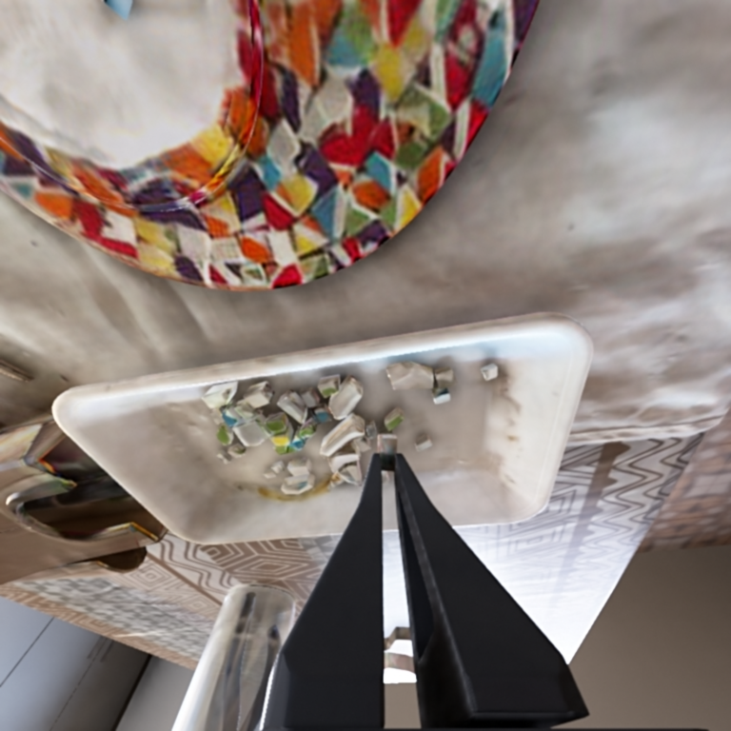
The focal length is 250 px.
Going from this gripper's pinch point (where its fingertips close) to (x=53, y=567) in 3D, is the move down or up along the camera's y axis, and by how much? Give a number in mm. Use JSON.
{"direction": "down", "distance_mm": 117}

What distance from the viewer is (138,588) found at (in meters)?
0.336

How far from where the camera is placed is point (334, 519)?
0.191 m

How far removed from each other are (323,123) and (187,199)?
0.054 metres

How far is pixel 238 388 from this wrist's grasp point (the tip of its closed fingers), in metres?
0.099

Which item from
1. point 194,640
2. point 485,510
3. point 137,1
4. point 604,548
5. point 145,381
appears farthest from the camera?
point 194,640

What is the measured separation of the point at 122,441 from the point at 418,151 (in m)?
0.218

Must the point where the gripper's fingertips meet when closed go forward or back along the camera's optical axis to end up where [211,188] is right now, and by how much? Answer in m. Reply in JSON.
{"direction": "back", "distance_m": 0.030}

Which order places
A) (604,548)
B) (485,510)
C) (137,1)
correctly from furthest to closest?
(604,548)
(485,510)
(137,1)

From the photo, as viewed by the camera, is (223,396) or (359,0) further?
(223,396)

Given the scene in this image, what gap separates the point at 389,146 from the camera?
8.6cm

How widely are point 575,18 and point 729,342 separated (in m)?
0.175

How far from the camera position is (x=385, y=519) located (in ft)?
0.610

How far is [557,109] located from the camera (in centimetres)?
9.3

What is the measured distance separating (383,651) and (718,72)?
19.4cm

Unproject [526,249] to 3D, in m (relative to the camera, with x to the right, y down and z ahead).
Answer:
(0.075, -0.053, 0.117)

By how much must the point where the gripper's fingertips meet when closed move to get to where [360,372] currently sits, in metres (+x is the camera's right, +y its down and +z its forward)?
(-0.013, -0.041, 0.027)

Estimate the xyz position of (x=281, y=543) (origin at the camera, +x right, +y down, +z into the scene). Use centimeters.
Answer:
(-8.8, 18.6, 26.5)

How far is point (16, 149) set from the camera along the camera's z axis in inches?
3.23

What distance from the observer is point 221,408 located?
0.158 m

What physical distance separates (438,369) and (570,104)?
0.114 meters

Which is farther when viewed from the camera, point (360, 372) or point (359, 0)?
point (360, 372)

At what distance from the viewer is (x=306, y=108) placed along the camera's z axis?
8.1 cm

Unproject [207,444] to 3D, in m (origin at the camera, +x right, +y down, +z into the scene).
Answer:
(-0.113, 0.056, 0.180)

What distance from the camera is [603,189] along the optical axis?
10.4 centimetres

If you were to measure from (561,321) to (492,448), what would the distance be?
102 millimetres

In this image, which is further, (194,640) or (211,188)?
(194,640)
